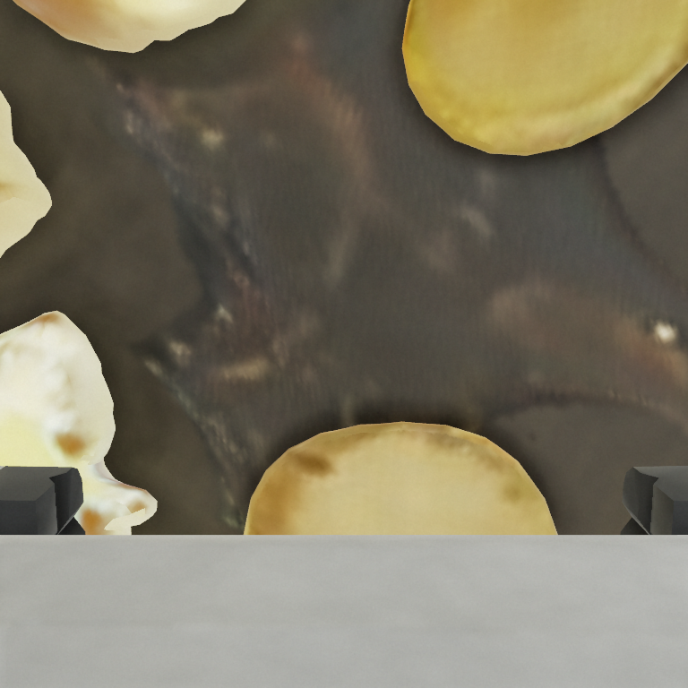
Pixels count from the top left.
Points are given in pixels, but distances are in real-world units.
Euclidean distance the spot at pixel column 138, row 457 to the spot at pixel column 438, row 243	98 millimetres
camera range to the spot at pixel column 206, row 683	44 millimetres
the spot at pixel column 113, row 504 ↔ the spot at pixel column 508, row 167 distance	128 millimetres
the spot at pixel column 262, row 200 / the spot at pixel column 206, row 683 distance	173 millimetres
the spot at pixel column 113, row 504 distance to camera	189 millimetres
camera range to the spot at pixel column 438, row 243	209 millimetres
range to the spot at pixel column 138, row 457	218 millimetres
